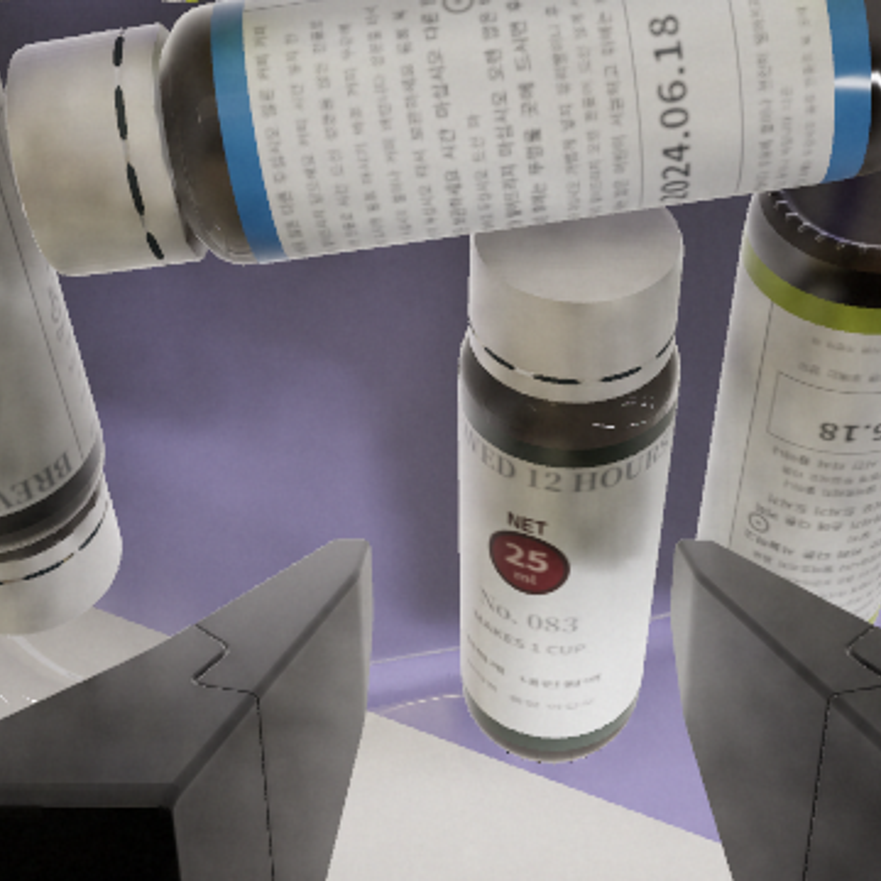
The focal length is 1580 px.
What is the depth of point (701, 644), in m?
0.153
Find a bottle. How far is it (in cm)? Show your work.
Pixel: (542, 666)
Edges: (460, 543), (657, 555)
Apparent size = √((657 - 460)² + (555 - 543)²) = 197 px
Real size ≈ 2.3 cm
Distance from the camera = focal length × real size / apparent size = 1580 × 2.3 / 197 = 18.4 cm
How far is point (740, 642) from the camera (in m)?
0.140
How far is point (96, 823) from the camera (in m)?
0.098
